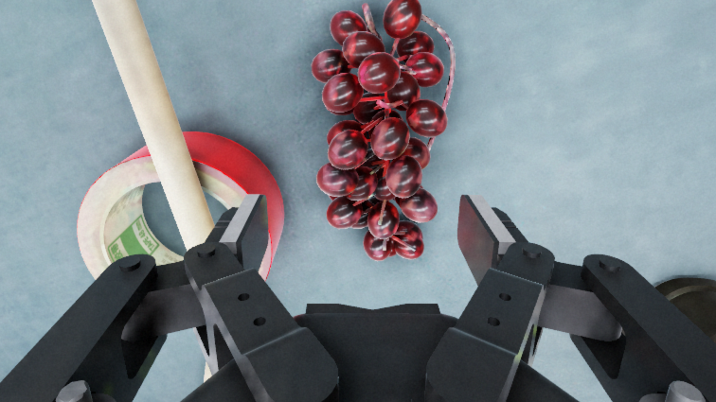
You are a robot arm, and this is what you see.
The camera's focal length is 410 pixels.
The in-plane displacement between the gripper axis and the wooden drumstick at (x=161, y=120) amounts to 3.5 in to the left and 1.2 in up.
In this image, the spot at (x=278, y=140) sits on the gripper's left.
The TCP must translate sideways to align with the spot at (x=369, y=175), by 0.2 in to the right.
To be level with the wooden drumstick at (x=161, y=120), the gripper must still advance 1.3 in.
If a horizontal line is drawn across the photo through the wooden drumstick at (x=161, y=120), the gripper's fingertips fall below it.
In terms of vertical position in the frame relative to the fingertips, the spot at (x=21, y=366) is further down.
